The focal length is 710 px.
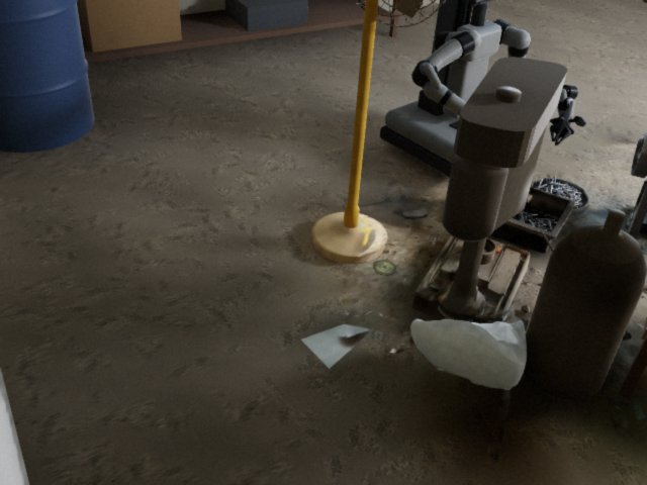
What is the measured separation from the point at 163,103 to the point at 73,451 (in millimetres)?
2166

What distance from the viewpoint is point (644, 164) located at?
274.0 centimetres

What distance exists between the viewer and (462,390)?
7.245 ft

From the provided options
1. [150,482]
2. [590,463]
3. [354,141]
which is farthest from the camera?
[354,141]

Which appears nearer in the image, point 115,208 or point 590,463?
point 590,463

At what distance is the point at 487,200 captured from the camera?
74.50 inches

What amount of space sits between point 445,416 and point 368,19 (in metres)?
1.26

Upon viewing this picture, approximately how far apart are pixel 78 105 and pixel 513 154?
2185 millimetres

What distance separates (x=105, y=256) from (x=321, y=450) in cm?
116.6

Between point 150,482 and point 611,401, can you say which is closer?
point 150,482

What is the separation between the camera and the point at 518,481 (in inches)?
76.89

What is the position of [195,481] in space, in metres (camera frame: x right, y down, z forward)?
(-0.343, 0.641, 1.898)

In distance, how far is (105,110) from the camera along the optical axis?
11.748ft

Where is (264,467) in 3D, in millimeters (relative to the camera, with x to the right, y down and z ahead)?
(-163, 618, 1945)

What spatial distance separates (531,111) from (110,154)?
6.644 ft

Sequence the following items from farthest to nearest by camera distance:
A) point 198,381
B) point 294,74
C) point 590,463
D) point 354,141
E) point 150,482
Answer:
point 294,74 → point 354,141 → point 198,381 → point 590,463 → point 150,482

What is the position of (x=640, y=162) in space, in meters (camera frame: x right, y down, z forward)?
(1.228, -0.311, 2.741)

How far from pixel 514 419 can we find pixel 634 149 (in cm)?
201.3

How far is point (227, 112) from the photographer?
3637mm

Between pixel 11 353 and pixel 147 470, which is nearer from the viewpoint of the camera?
pixel 147 470

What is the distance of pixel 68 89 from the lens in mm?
3174

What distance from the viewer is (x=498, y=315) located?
240.6 cm

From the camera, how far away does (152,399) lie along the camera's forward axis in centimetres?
211.2
